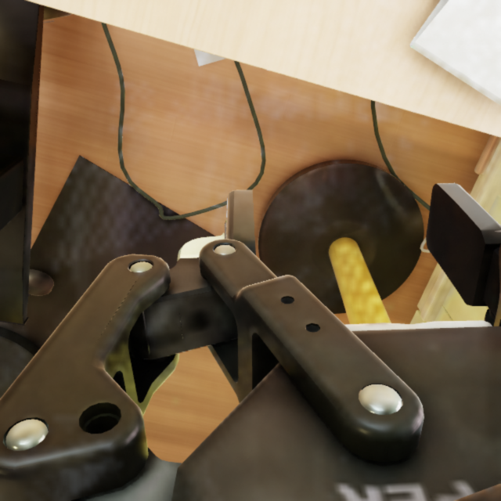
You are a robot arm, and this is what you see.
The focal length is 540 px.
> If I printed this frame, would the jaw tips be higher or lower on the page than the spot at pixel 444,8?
lower
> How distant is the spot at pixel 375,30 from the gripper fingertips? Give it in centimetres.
16.8 centimetres
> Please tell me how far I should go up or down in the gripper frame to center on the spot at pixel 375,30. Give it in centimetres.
up: 3.7 centimetres
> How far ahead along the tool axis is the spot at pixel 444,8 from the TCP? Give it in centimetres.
13.9 centimetres
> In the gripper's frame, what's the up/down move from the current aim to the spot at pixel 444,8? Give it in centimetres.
up: 4.9 centimetres
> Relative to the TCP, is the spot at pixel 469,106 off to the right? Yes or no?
yes
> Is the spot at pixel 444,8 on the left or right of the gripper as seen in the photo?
right
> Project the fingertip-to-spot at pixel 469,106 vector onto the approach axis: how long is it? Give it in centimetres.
15.5 centimetres
